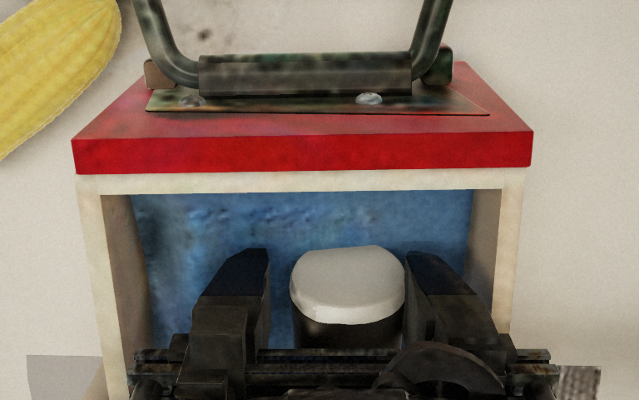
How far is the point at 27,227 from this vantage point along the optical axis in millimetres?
277

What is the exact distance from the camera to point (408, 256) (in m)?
0.196

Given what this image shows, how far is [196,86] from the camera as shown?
207 millimetres

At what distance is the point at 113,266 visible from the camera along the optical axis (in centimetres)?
18.7

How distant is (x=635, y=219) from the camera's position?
0.274 m

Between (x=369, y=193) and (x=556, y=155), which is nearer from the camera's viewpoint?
(x=369, y=193)

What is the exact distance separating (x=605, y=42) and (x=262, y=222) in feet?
0.465

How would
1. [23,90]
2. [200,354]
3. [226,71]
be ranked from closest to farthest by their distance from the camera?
[200,354]
[226,71]
[23,90]

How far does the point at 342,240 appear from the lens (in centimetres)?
21.0

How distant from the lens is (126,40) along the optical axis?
249 mm

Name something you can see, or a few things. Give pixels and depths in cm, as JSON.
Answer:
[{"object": "drawer", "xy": [343, 102], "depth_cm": 19.7}]

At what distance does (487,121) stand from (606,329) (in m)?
0.158

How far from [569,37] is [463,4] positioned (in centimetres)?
4.0

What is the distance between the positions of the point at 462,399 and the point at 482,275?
0.161 ft

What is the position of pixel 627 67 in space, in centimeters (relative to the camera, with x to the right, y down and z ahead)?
(11.1, -4.8, 25.1)

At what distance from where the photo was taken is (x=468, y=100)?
195mm

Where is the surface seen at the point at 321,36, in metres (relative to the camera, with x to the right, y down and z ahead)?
(0.001, -0.058, 0.248)

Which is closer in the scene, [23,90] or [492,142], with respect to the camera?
[492,142]
